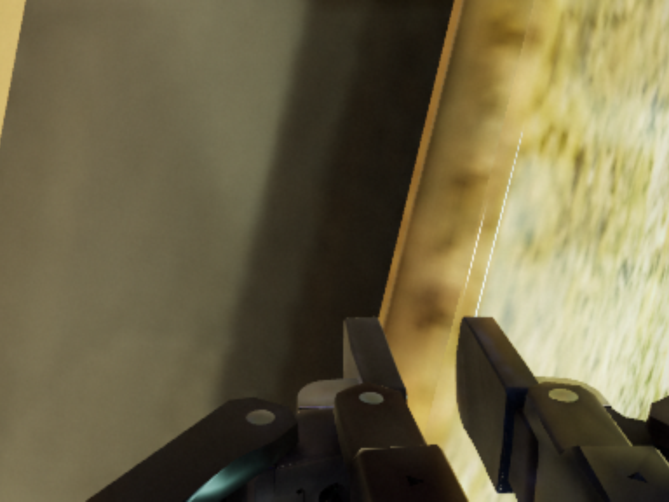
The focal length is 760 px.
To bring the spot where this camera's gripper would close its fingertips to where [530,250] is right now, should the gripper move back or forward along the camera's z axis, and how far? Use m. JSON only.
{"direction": "forward", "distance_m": 0.129}

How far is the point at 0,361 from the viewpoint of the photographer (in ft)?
1.046

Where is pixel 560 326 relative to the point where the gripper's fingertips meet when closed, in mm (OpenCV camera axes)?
(85, 11, 179)

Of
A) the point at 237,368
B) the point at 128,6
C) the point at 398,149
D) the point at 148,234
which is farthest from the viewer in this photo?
the point at 398,149

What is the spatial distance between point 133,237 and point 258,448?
264mm

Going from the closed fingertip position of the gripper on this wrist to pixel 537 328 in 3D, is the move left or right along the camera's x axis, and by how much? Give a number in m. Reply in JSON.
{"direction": "right", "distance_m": 0.068}

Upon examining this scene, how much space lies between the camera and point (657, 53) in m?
0.369

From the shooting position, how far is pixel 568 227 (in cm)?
32.9

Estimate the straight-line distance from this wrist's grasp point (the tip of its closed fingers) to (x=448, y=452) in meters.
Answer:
0.126

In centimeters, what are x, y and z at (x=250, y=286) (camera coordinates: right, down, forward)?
(-4.8, 2.0, 43.1)

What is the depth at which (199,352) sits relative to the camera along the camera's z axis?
0.411m

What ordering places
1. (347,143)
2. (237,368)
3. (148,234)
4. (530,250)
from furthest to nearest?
(347,143)
(237,368)
(148,234)
(530,250)

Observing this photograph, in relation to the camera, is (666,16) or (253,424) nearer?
(253,424)

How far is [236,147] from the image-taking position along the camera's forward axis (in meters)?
0.397

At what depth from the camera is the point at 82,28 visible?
0.312 m

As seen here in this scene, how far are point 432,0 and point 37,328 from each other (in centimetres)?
33.0

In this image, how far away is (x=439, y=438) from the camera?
0.277m

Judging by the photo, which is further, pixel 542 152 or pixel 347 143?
pixel 347 143

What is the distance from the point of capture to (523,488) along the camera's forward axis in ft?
0.424

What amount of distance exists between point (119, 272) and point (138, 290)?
0.016 m

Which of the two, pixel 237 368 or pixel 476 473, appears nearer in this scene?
pixel 476 473

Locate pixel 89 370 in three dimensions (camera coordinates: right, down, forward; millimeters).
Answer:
(-114, 55, 356)

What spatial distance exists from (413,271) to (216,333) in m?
0.172

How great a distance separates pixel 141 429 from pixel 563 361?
0.700 ft

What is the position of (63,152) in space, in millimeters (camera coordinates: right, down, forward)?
(-113, -41, 319)

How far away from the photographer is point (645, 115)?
1.238 feet

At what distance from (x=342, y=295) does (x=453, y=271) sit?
0.239m
